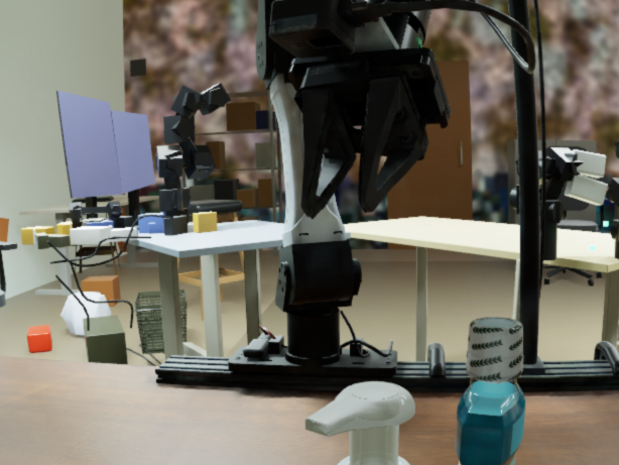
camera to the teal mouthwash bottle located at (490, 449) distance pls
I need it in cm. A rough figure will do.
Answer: around 32 cm
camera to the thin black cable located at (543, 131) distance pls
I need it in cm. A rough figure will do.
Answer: around 71 cm
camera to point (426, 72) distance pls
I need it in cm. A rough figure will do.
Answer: around 39 cm
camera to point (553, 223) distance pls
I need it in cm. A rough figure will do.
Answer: around 164 cm
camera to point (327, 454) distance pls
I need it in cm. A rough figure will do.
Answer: around 56 cm
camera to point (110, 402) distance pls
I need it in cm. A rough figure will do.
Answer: around 69 cm
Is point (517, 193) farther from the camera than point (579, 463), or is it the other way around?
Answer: point (517, 193)
